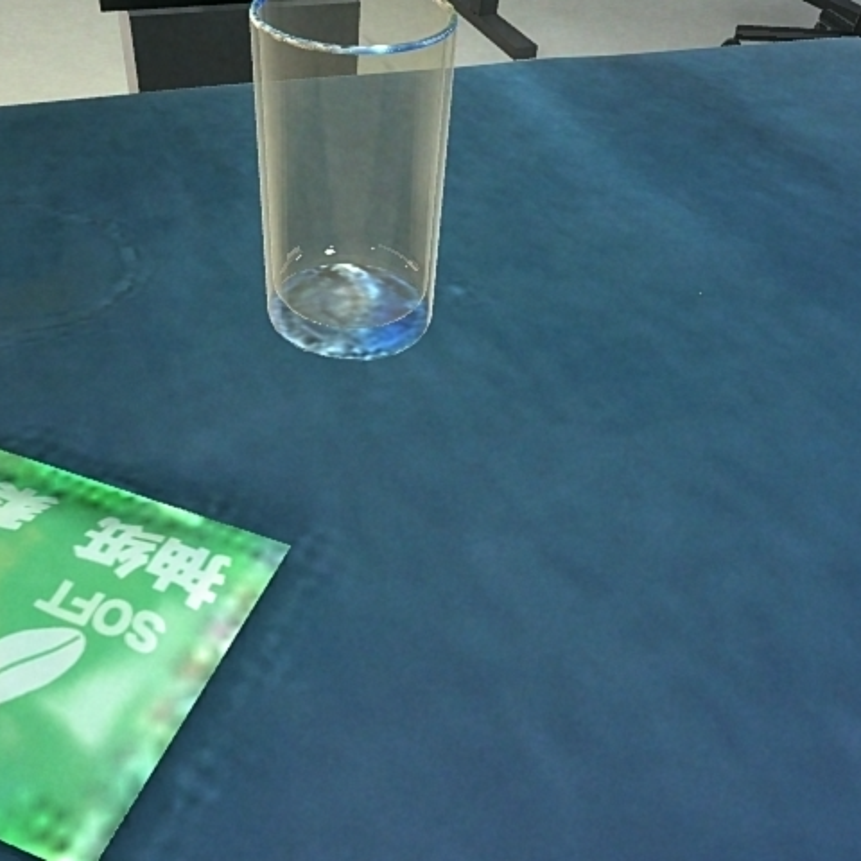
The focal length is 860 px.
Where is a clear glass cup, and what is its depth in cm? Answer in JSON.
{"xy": [357, 298], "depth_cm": 25.5}
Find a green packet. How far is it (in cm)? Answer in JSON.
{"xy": [67, 635], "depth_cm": 19.1}
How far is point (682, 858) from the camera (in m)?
0.166
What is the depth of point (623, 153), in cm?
38.3
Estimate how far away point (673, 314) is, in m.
0.295
